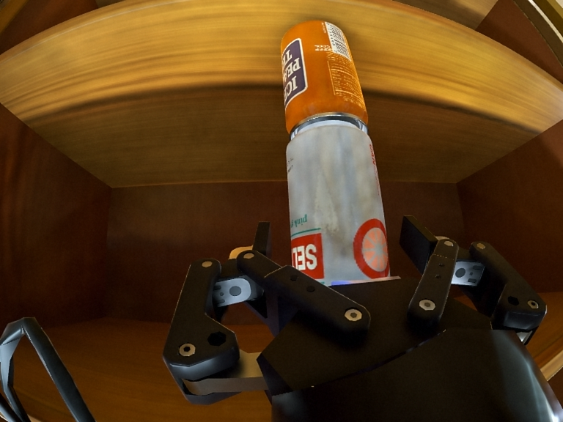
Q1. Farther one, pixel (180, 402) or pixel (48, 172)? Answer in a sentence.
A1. Comparing pixel (48, 172) and pixel (180, 402), the more distant object is pixel (48, 172).

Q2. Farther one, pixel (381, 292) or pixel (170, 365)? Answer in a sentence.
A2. Comparing pixel (170, 365) and pixel (381, 292), the more distant object is pixel (381, 292).

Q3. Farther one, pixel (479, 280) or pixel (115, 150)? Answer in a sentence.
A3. Comparing pixel (115, 150) and pixel (479, 280), the more distant object is pixel (115, 150).

